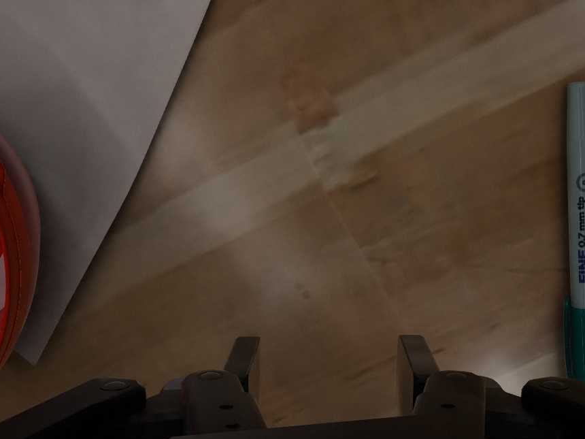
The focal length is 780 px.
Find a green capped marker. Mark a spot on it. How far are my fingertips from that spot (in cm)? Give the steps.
Where the fingertips would meet: at (329, 372), depth ≈ 20.5 cm
Green capped marker: at (575, 158), depth ≈ 30.9 cm
Ahead = object depth - fingertip depth = 30.9 - 20.5 = 10.4 cm
Right of the fingertips ≈ 10.0 cm
Down from the fingertips ≈ -7.1 cm
Straight-line distance = √(ahead² + right² + down²) = √(10.4² + 10.0² + (-7.1)²) = 16.1 cm
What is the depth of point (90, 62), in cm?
30.4
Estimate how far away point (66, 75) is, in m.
0.306
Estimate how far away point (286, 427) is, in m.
0.073
